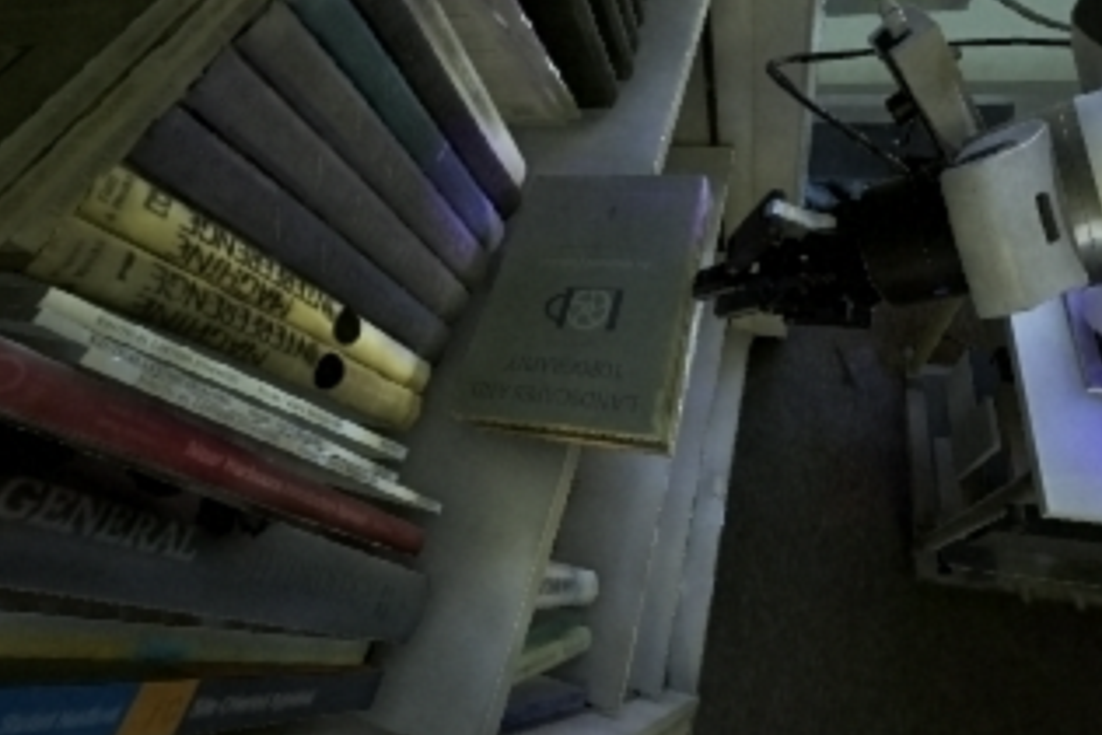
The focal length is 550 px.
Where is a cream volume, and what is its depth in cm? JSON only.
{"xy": [110, 211], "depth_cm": 23.4}
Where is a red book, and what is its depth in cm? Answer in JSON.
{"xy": [8, 393], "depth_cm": 16.7}
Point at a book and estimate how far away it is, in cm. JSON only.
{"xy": [620, 302], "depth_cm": 41.5}
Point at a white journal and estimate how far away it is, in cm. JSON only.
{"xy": [250, 390], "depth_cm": 29.1}
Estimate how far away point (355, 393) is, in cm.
37.3
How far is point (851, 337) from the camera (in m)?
1.705
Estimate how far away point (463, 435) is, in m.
0.422
